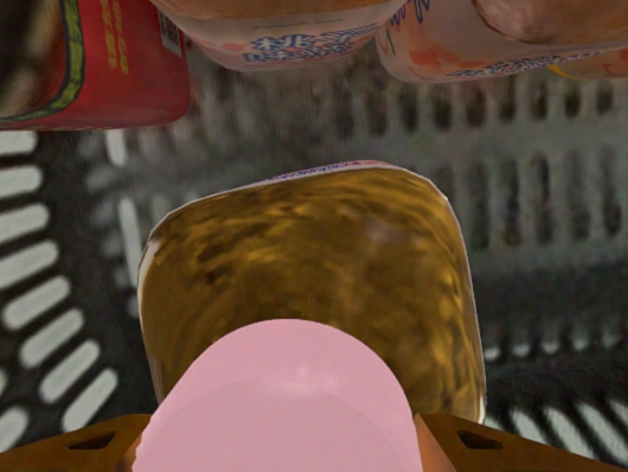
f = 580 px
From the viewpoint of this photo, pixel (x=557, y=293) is 310 mm away.
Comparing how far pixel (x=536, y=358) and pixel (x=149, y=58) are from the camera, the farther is pixel (x=536, y=358).
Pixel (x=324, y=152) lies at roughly 292 mm from the camera.
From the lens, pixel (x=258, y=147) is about 290 mm away.
